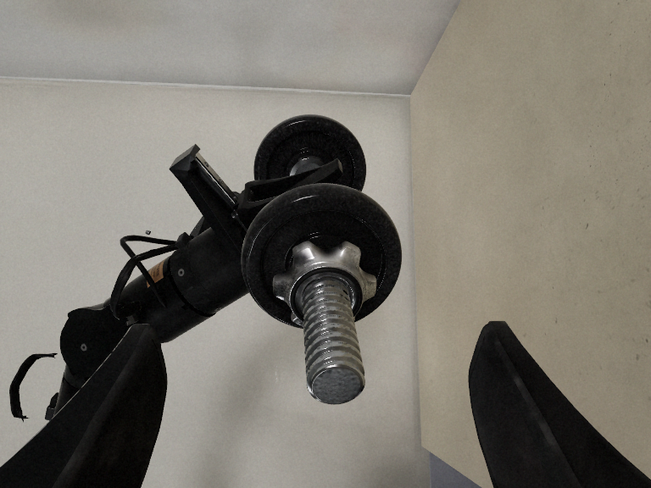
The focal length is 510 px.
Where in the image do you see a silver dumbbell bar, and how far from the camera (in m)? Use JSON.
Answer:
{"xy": [325, 317], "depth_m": 0.228}

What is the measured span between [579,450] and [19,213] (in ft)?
3.551

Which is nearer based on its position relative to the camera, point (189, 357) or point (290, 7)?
point (290, 7)

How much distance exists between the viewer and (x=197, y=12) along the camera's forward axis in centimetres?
81.8

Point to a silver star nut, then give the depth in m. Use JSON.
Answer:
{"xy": [358, 280], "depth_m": 0.259}

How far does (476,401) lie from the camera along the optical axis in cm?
12.6

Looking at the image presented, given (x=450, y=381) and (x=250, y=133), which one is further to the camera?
(x=250, y=133)

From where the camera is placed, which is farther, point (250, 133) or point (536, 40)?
point (250, 133)

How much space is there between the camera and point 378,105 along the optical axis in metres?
1.077

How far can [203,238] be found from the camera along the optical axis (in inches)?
14.59

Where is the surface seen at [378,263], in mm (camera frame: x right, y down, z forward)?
(31, 11, 296)

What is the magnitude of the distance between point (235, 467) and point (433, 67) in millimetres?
808

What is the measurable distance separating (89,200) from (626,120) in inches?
35.63

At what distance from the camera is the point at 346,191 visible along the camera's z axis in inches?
10.79

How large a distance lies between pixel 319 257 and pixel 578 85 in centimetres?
35.3

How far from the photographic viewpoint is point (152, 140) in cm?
101.8

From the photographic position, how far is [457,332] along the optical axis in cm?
78.0

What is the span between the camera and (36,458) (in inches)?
3.47

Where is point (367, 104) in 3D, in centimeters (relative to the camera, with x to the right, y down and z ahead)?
(8.8, -29.3, 107.5)
